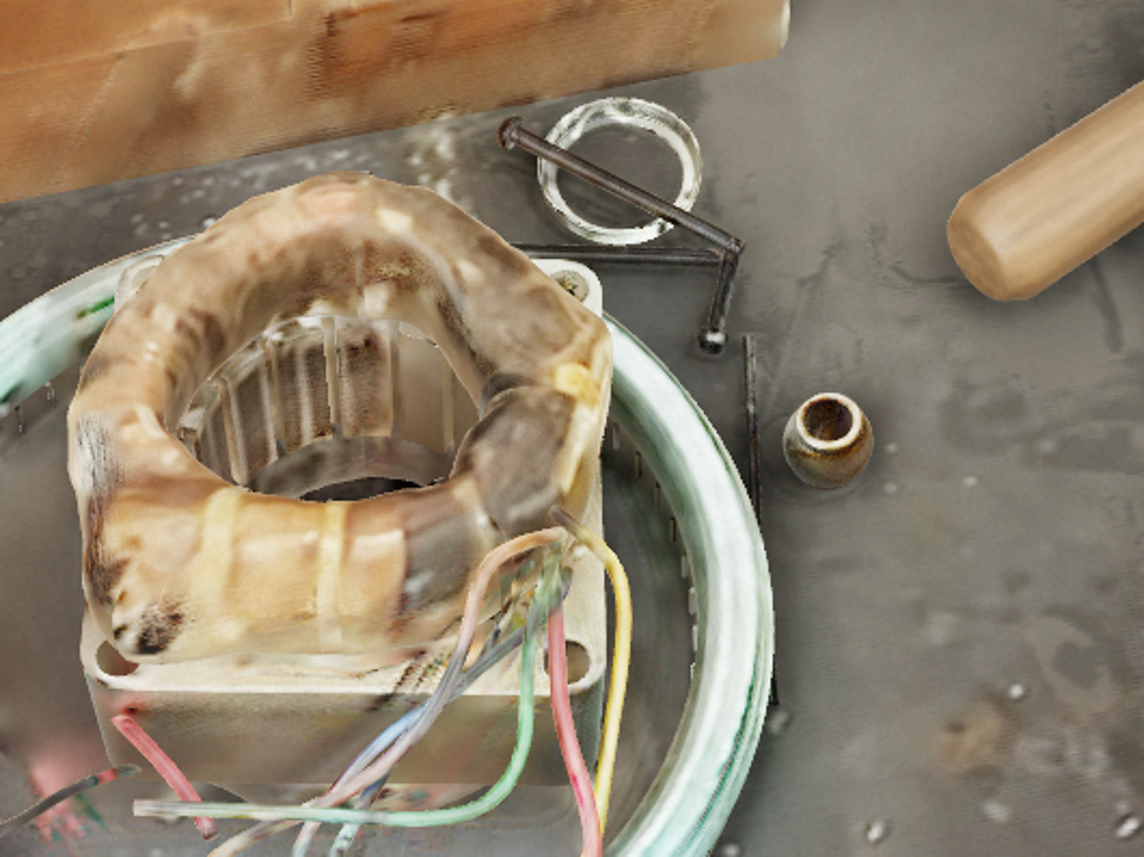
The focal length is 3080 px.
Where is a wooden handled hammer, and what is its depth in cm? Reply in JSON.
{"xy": [1065, 199], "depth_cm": 54.0}
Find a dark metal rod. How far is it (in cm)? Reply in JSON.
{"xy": [713, 337], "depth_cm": 54.8}
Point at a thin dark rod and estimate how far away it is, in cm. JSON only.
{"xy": [747, 398], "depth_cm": 54.5}
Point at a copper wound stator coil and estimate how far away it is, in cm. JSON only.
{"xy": [171, 439], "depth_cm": 45.7}
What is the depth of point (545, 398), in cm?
45.7
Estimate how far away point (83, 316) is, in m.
0.539
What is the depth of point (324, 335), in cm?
50.1
